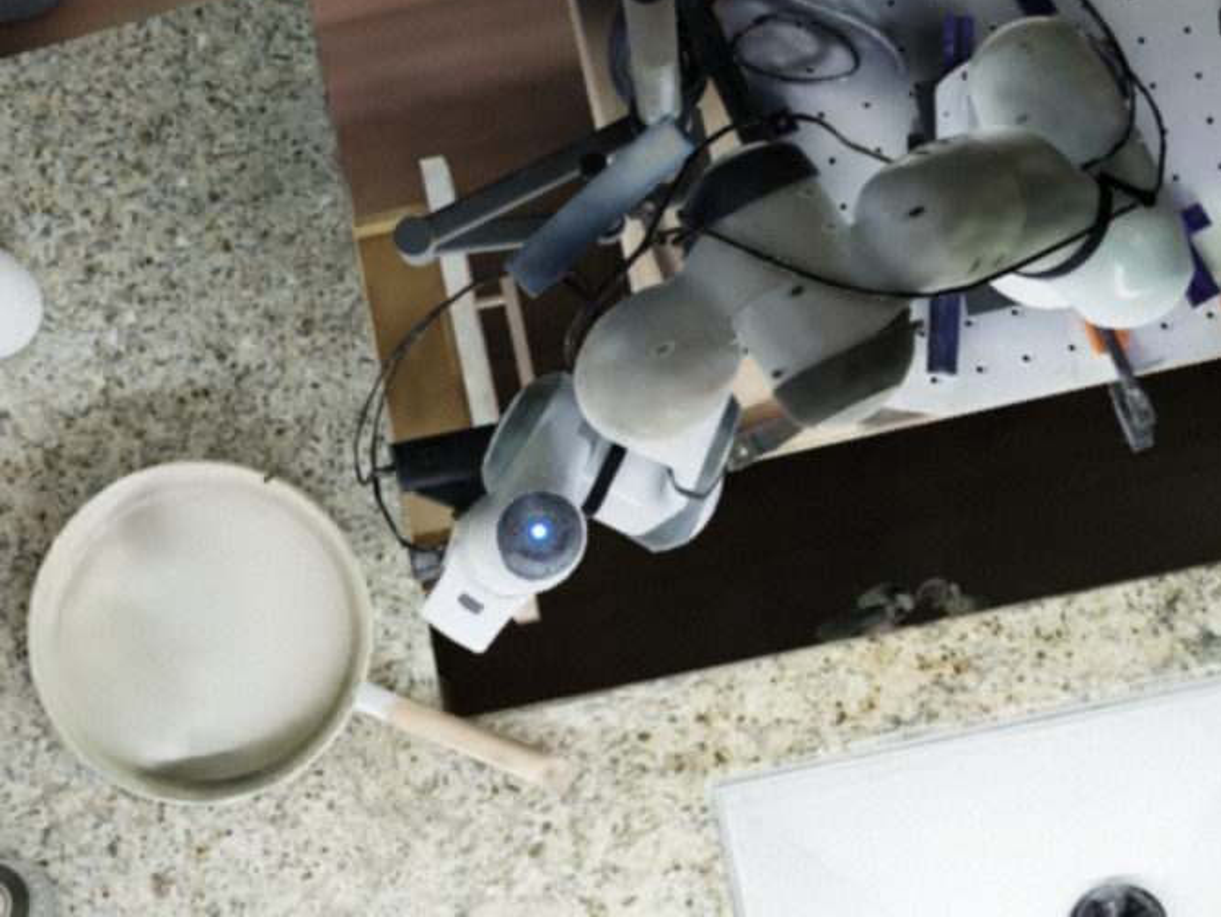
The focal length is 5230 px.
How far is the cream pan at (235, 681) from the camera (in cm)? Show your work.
Physical size ≈ 23.6 cm
Edges: (294, 486), (303, 769)
Size in the image = √((303 − 294)² + (769 − 486)²) = 283 px
Distance = focal length × physical size / size in the image = 5230 × 23.6 / 283 = 436.1 cm
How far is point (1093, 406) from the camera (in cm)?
528.4
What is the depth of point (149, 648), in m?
4.396
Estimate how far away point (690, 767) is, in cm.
438.3
